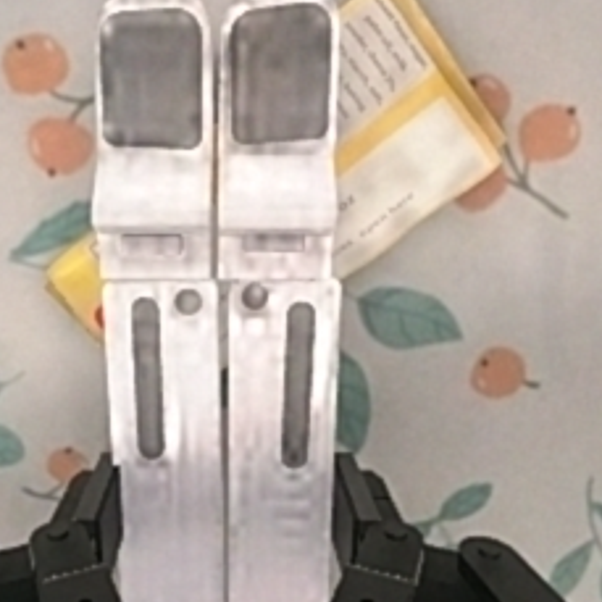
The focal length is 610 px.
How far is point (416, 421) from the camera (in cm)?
25.5
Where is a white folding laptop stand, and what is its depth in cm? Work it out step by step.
Location: (266, 400)
Edge pixels: (102, 310), (338, 308)
Apparent span = √((338 − 102)² + (310 − 308)²) = 236 px
Physical span ≈ 6.0 cm
Distance = focal length × physical span ÷ apparent span = 610 × 6.0 ÷ 236 = 15.5 cm
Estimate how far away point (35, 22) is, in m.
0.216
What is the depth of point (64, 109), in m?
0.224
